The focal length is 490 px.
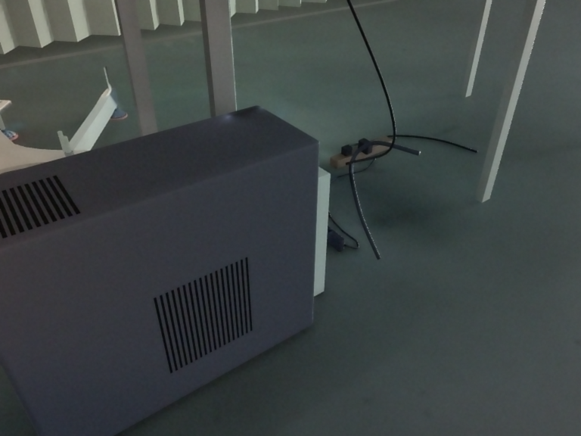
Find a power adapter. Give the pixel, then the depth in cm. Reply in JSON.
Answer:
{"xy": [337, 240], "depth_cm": 116.9}

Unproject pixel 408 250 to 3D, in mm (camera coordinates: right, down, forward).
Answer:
(289, 80, 1189)

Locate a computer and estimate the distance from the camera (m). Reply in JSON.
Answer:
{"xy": [126, 253], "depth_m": 0.631}

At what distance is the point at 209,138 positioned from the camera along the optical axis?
2.472ft

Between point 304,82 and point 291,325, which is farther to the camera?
point 304,82

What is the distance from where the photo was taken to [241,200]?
0.70 m

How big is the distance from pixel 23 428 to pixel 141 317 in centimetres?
32.9

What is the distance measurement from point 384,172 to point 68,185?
1043 mm

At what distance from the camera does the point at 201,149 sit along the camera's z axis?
723 millimetres

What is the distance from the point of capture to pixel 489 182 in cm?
132.5

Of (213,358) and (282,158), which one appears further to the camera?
(213,358)

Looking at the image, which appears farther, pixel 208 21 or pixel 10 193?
pixel 208 21

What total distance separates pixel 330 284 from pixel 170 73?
1.53 meters

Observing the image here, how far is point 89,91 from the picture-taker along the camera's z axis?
2.05 m

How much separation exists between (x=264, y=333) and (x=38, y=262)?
44.1 centimetres

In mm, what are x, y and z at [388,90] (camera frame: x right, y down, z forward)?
(414, -539, 2060)

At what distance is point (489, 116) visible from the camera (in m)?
1.84

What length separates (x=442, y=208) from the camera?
1.34 meters

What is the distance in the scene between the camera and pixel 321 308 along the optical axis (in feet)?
3.39
